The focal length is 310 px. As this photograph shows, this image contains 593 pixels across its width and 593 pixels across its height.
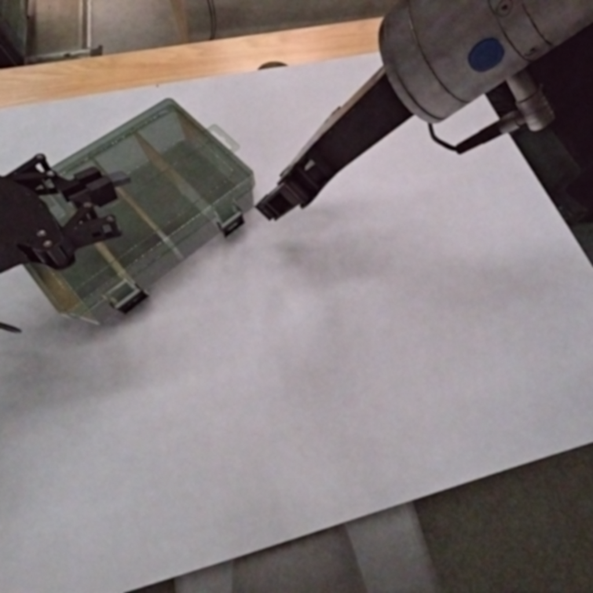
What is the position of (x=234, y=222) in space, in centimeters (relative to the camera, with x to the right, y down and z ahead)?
(-6.2, -7.4, 30.8)

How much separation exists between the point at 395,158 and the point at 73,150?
1.193ft

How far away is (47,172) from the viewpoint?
0.24 m

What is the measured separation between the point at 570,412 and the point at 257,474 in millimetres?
275

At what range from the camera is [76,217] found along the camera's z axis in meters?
0.22

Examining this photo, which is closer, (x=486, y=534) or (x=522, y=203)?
(x=522, y=203)

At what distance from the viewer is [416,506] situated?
2.742 feet

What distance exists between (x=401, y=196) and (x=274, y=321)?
0.20 m

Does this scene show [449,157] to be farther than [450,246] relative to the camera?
Yes

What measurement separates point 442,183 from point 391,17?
24.2cm

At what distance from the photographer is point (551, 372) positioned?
281 mm

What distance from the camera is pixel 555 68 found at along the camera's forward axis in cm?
105.0

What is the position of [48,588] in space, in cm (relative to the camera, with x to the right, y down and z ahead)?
(-17.7, 20.8, 22.0)

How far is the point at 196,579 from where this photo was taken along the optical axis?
55.4 centimetres

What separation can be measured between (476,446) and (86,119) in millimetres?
528

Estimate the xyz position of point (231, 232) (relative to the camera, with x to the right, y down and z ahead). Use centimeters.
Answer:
(-6.5, -6.4, 31.0)

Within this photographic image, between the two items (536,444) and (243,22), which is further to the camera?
(243,22)

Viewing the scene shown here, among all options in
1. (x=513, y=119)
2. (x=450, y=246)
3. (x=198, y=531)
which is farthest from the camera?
(x=450, y=246)

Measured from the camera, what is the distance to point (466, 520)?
829 mm

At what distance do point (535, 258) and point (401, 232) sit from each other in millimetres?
140

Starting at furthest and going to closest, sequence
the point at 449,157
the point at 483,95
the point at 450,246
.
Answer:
the point at 483,95 > the point at 449,157 > the point at 450,246

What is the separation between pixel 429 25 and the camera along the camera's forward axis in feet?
0.40

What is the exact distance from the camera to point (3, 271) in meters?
0.21
